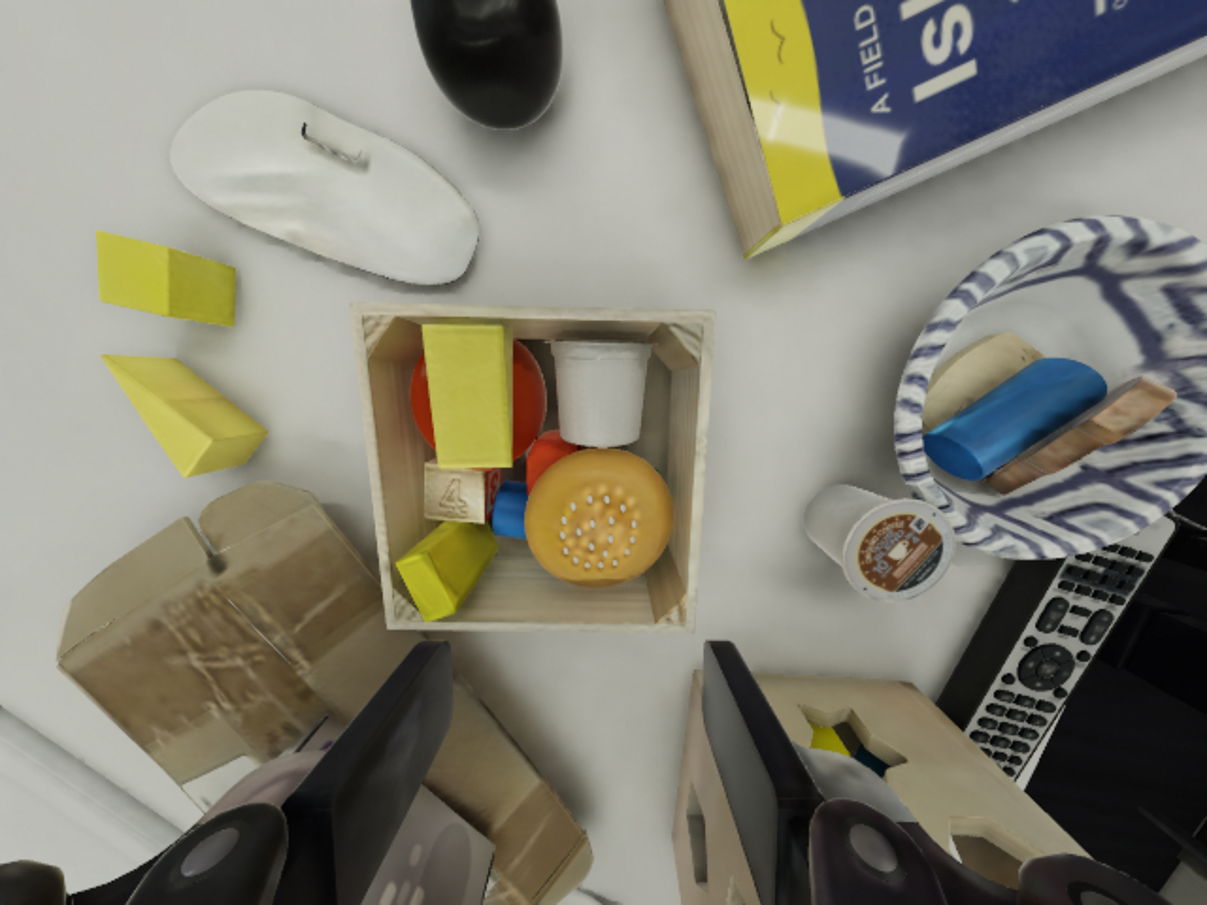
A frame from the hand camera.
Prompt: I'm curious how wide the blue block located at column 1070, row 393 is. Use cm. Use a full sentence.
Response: The width across the blue block located at column 1070, row 393 works out to 3.0 centimetres.

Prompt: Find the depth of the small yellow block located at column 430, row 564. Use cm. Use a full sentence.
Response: The small yellow block located at column 430, row 564 is at a depth of 14.5 centimetres.

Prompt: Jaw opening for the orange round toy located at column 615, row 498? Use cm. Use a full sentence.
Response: Measured across, the orange round toy located at column 615, row 498 comes to 6.8 centimetres.

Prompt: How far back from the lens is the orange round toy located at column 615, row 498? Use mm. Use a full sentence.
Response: Seen from the camera, the orange round toy located at column 615, row 498 lies at a depth of 153 millimetres.

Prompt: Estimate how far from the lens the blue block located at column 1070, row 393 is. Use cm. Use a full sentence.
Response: Measured from the camera, the blue block located at column 1070, row 393 is 15.5 centimetres away.

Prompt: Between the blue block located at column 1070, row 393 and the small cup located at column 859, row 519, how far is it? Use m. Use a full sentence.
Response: The 3D distance between the small cup located at column 859, row 519 and the blue block located at column 1070, row 393 comes to 0.106 metres.

